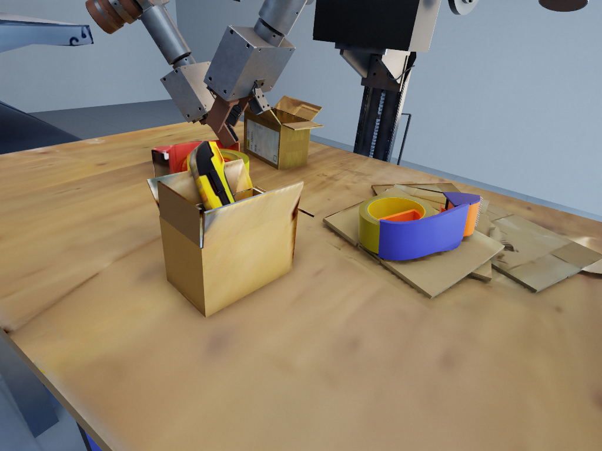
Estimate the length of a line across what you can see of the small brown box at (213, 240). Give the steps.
Actual size ≈ 15.1 cm
Edge pixels: (163, 251), (296, 222)
Apparent size = √((296 - 163)² + (251 - 222)²) = 136 px
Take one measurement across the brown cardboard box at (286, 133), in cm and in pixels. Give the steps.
Actual size ≈ 16.4 cm
Edge pixels: (244, 120), (309, 141)
Apparent size = √((309 - 244)² + (141 - 120)²) = 68 px
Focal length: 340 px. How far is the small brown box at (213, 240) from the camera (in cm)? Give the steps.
Depth = focal length · actual size / apparent size = 340 · 15.1 / 136 = 37.8 cm
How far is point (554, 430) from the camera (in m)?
0.285
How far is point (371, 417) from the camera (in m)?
0.280
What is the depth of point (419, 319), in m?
0.384
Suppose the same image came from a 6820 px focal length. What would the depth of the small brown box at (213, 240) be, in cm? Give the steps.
Depth = focal length · actual size / apparent size = 6820 · 15.1 / 136 = 757.2 cm
